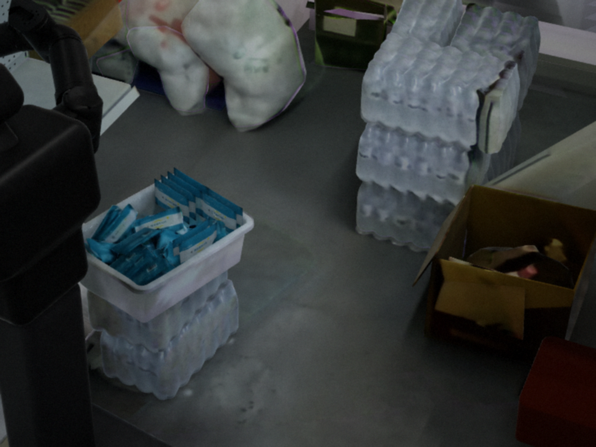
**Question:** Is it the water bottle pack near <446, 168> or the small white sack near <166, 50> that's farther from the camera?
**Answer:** The small white sack is deeper.

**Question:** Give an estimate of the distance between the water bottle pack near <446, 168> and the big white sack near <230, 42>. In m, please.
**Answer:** Roughly 1.01 metres.

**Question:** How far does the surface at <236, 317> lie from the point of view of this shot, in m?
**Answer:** Roughly 3.84 metres from the viewpoint.

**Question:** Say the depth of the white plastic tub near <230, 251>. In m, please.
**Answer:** I'd estimate 3.47 metres.

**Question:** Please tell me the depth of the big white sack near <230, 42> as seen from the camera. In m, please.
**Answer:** Looks like 4.56 metres.

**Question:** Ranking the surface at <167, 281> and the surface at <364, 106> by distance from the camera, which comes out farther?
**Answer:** Looks like the surface at <364, 106>.

